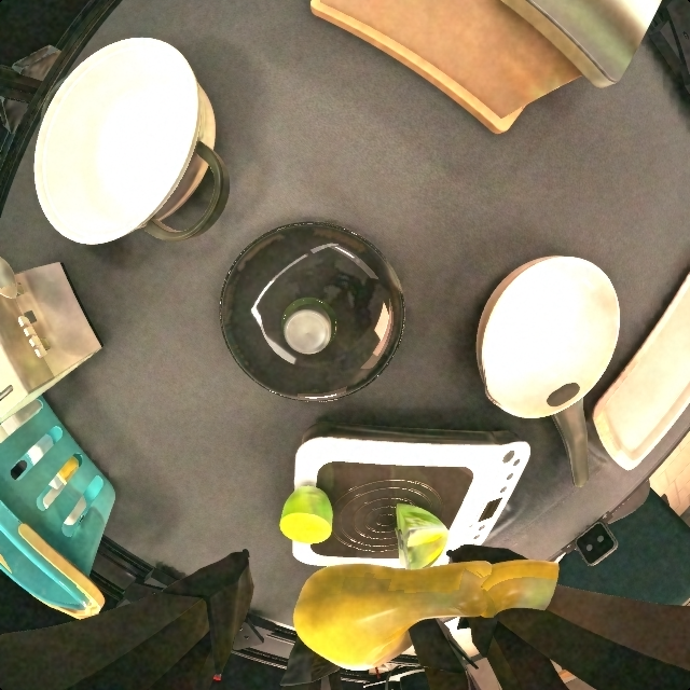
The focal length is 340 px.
Query: Hey, which is nearer the camera, the white pan seen at <527, 344> or the black pot lid seen at <321, 322>?
Result: The black pot lid
Query: Hey, which is nearer the camera, the spot at pixel <113, 397> or the spot at pixel <542, 109>?
Result: The spot at pixel <542, 109>
Query: Hey, which is nearer the camera, the spot at pixel <332, 88> or the spot at pixel <309, 538>?
Result: The spot at pixel <332, 88>
Query: Hey, which is nearer the camera, the white pot seen at <123, 160> or the spot at pixel <377, 651>?
Result: The spot at pixel <377, 651>
Query: Find out if the spot at pixel <335, 334> is farther than 0.4 meters from the camera
Answer yes or no.
Result: No
